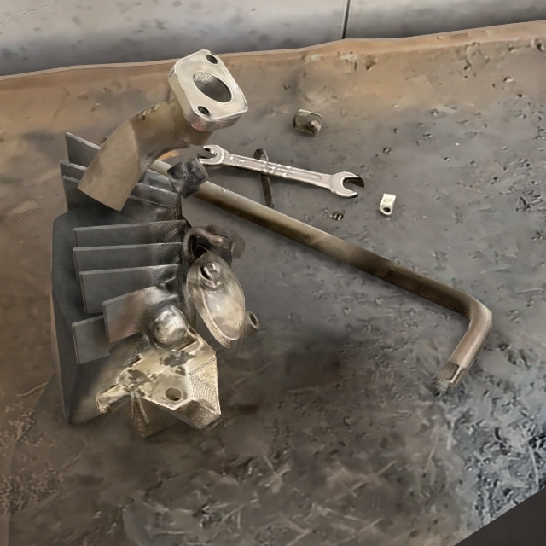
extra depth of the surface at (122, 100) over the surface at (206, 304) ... 9.3 inches
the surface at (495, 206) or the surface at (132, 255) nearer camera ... The surface at (132, 255)
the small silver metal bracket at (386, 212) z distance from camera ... 42.7 inches
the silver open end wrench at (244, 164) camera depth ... 43.7 inches
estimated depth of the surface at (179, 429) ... 38.0 inches
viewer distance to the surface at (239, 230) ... 42.5 inches
